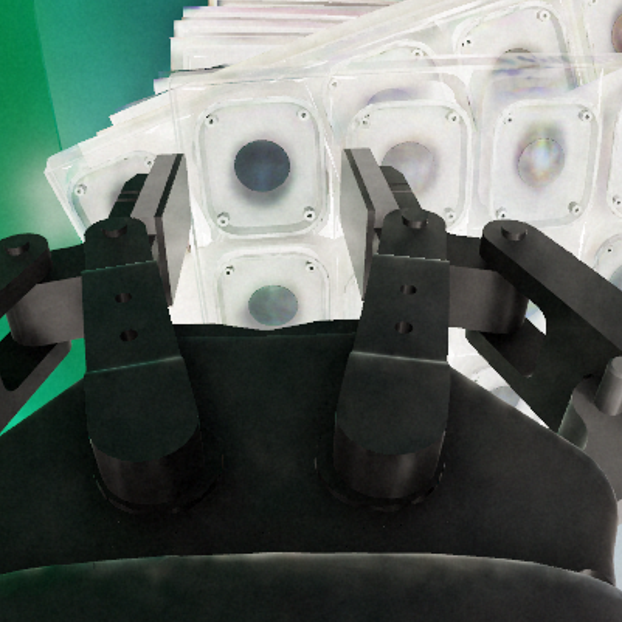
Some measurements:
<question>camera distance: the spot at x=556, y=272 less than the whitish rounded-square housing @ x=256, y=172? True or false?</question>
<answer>true</answer>
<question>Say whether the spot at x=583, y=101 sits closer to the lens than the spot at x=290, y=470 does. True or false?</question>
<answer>false</answer>
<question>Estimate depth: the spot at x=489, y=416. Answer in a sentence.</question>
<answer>From the lens, the spot at x=489, y=416 is about 3.0 inches away.</answer>
